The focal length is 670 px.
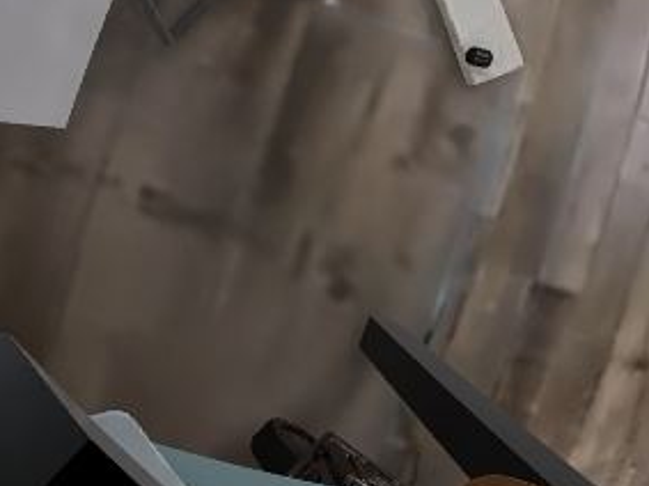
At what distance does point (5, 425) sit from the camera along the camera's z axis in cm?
2.1

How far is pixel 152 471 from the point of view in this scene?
184 millimetres

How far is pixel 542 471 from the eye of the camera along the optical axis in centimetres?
49.0

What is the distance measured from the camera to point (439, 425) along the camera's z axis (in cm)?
66.5

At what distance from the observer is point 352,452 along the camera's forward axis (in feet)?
2.255

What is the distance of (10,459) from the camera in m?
0.018

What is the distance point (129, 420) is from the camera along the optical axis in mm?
180
